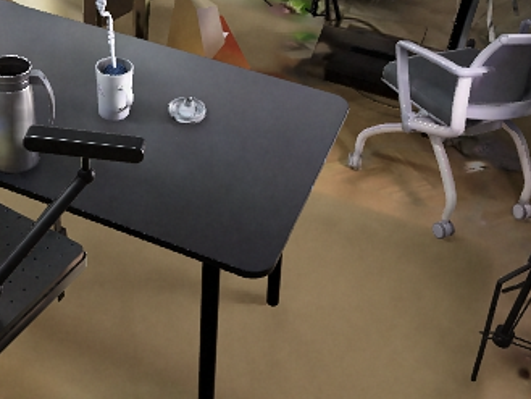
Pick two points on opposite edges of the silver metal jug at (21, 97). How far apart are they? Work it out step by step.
True size ≈ 24.1 cm
Endpoints: (20, 56), (23, 172)
Size in the image = √((23 − 20)² + (172 − 56)²) = 116 px
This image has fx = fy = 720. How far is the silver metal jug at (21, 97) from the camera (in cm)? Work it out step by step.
Depth = focal length × true size / size in the image = 720 × 24.1 / 116 = 149.6 cm
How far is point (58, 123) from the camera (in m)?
1.638
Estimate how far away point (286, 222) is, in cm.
142.6
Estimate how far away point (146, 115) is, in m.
1.696
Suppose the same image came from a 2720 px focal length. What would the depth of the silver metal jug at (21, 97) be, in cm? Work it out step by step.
Depth = focal length × true size / size in the image = 2720 × 24.1 / 116 = 565.1 cm
